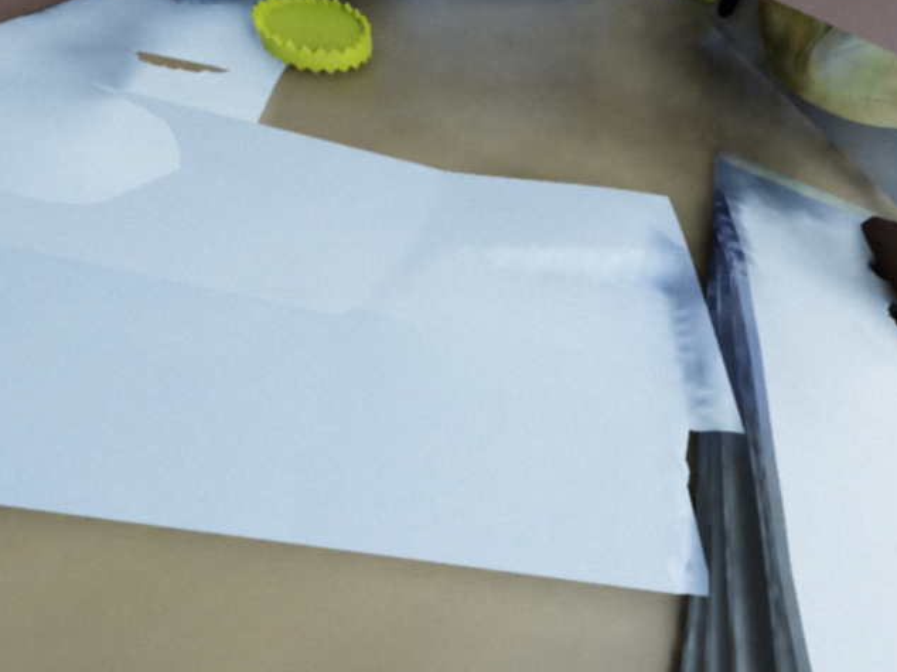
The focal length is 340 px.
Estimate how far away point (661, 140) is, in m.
0.122
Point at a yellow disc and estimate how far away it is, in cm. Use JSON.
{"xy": [304, 19], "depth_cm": 10.3}
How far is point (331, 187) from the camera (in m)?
0.082
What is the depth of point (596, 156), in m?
0.110
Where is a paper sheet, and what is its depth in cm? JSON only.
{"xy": [99, 430], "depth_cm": 5.1}
